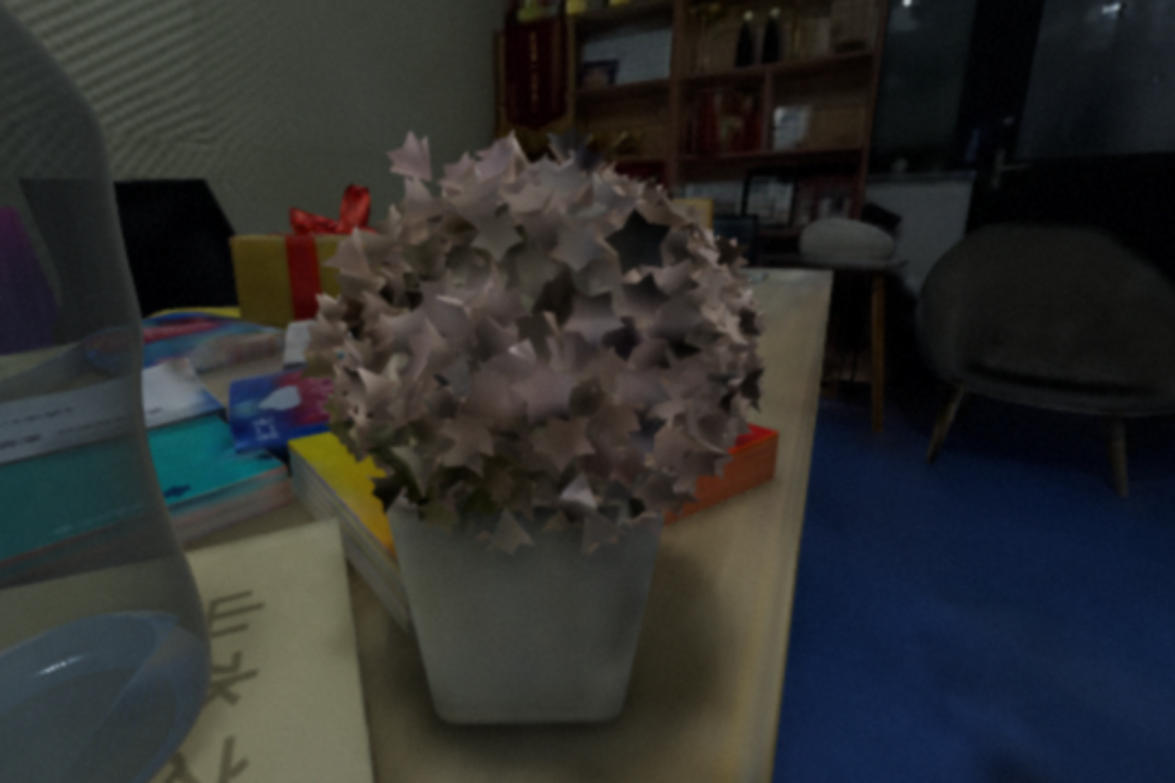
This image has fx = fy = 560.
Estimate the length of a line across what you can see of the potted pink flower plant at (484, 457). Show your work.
Actual size ≈ 12.5 cm
Endpoints: (412, 613), (617, 174)
Size in pixels = √((617 - 412)² + (613 - 174)²) = 485 px
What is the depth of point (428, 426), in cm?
12.2
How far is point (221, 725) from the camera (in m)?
0.15
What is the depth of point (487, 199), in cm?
11.1
